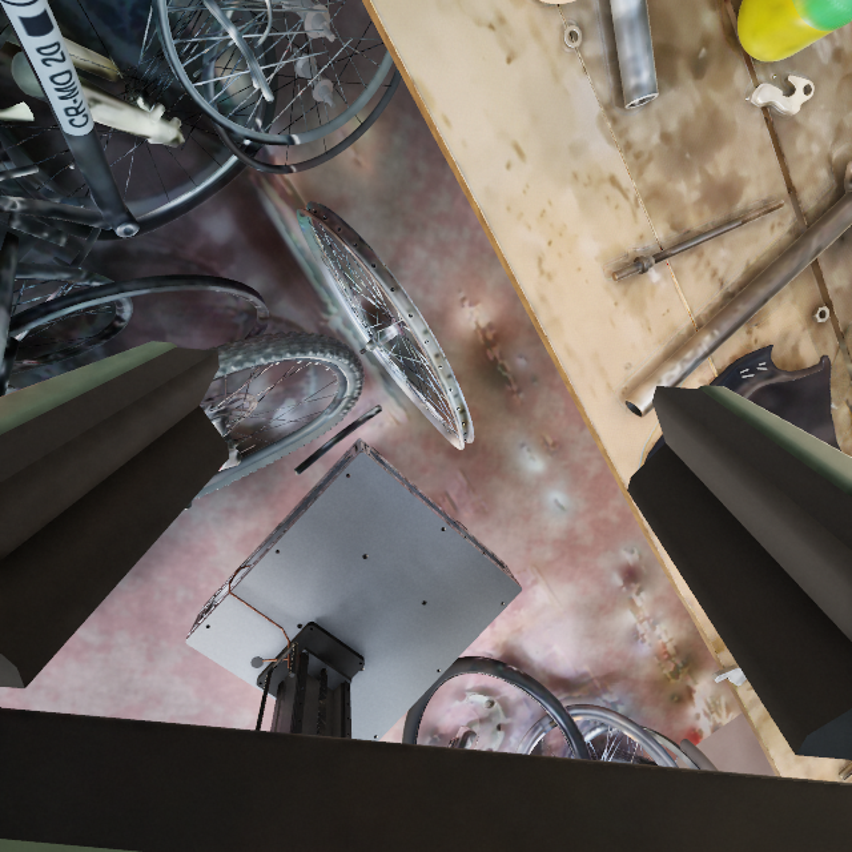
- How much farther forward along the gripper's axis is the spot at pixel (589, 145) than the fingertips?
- 0.414 m
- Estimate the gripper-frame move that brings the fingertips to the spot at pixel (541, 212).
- 0.087 m to the right, 0.034 m up, 0.393 m forward
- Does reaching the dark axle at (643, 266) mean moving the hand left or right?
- right
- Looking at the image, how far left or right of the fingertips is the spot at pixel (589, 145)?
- 0.128 m to the right
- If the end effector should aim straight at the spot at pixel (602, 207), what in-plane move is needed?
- 0.145 m to the right, 0.039 m up
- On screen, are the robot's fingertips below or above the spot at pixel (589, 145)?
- below
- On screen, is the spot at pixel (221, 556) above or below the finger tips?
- below
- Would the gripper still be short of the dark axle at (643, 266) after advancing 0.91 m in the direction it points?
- no
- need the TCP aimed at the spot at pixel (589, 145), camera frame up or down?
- up
